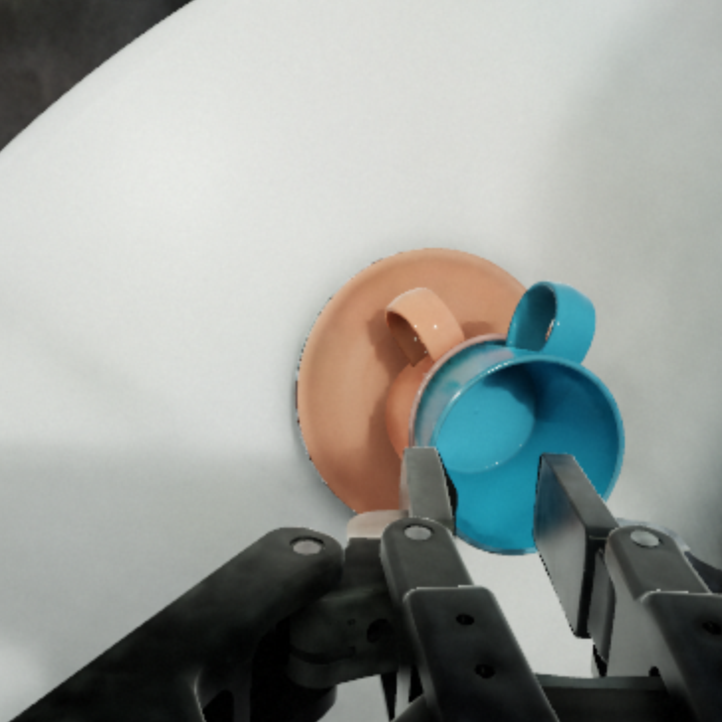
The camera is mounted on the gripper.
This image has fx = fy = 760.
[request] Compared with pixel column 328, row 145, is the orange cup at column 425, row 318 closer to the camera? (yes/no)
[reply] Yes.
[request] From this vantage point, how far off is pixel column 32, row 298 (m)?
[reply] Around 0.239 metres.
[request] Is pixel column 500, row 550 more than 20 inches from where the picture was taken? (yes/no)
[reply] No.
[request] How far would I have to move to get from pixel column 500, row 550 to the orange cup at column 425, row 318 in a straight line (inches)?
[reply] Around 2.7 inches.
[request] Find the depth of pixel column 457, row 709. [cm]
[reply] Around 8.1 centimetres.
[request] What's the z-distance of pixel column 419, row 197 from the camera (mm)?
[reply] Around 273 millimetres.
